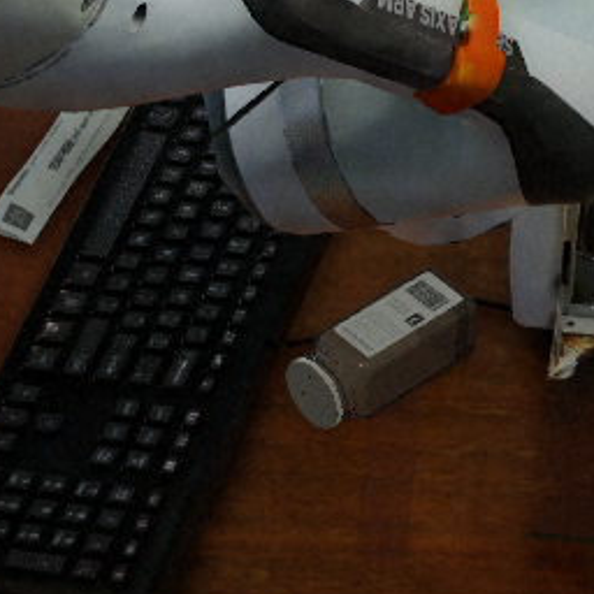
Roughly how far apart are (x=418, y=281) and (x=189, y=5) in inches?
32.74

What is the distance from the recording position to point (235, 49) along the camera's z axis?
5.049 ft

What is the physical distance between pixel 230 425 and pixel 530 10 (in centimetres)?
68.6

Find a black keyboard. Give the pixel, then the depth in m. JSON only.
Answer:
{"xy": [52, 465], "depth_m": 2.273}

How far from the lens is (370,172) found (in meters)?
1.70

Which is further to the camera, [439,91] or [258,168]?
[258,168]

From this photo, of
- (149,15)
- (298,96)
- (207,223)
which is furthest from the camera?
(207,223)

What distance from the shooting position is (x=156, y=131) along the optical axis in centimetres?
247.9

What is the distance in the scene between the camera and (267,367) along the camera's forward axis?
2.34 meters

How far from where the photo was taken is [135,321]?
2351 millimetres

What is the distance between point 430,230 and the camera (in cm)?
179.3

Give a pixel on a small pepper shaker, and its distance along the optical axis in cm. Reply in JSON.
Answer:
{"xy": [400, 328], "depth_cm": 231.5}

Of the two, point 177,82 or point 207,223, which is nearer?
point 177,82

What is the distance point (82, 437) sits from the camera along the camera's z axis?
90.05 inches

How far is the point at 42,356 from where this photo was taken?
2.34m

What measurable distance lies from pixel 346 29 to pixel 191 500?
728mm

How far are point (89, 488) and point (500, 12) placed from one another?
68.5 cm

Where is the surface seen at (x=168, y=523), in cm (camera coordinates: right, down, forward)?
(-6.7, 11.8, 223.3)

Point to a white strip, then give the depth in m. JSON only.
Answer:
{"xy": [17, 205], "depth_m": 2.427}

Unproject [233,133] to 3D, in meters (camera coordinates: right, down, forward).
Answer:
(-0.026, -0.066, 1.715)
